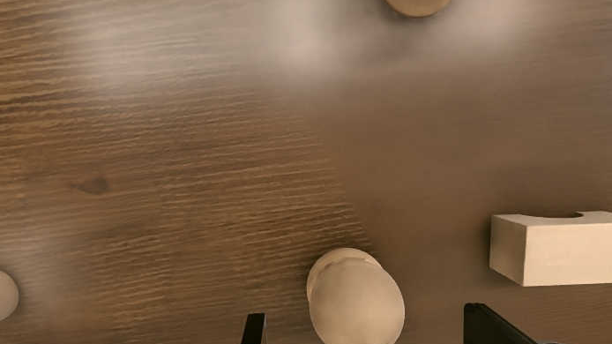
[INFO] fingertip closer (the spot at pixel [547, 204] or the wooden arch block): the wooden arch block
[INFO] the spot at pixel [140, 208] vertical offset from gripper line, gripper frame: 43 mm up
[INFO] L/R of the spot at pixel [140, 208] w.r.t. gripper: left
